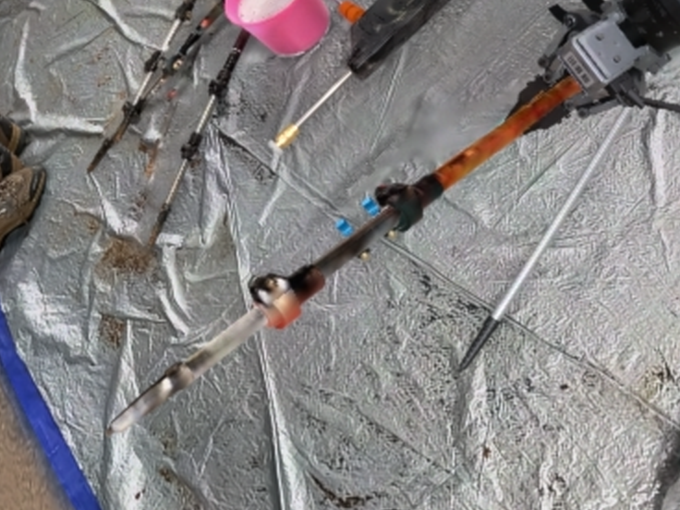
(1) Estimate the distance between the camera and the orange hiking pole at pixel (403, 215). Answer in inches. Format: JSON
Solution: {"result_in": 20.8}
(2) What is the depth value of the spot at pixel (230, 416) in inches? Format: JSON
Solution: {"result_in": 36.3}
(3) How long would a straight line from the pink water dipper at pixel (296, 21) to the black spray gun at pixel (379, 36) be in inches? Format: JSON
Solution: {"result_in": 5.5}
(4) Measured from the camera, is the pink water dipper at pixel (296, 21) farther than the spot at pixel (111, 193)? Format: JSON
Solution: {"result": false}
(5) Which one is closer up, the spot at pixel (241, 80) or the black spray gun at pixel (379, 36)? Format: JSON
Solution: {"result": "black spray gun at pixel (379, 36)"}
